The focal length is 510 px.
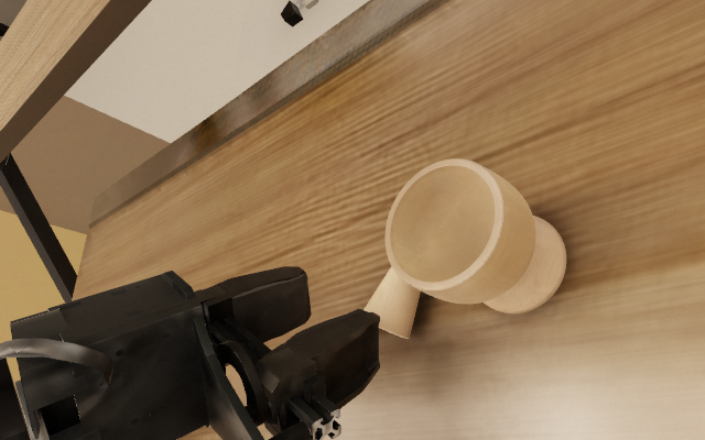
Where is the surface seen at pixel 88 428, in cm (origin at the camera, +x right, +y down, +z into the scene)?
(-7.4, 5.8, 14.3)

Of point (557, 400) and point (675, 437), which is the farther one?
point (557, 400)

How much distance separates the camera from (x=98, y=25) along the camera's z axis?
0.934 feet

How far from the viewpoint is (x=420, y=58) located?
0.291m

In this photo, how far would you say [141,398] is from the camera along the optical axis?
0.494 feet

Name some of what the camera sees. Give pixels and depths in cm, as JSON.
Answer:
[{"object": "wooden cup", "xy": [443, 234], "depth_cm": 20.0}]

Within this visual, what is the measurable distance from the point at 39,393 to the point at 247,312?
0.275ft

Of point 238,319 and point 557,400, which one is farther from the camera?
point 238,319

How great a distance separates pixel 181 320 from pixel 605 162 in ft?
0.545

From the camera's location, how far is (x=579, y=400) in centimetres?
17.9

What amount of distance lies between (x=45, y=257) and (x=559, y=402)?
538mm

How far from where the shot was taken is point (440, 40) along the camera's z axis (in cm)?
28.4

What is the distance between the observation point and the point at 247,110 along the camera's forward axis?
40.9cm

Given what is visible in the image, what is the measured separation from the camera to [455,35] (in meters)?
0.277

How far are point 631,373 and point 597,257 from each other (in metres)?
0.042

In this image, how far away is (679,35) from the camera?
19.6cm

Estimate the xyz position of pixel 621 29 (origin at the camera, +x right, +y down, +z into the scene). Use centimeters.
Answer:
(11.2, -8.0, 21.2)

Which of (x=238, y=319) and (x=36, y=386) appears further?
(x=238, y=319)
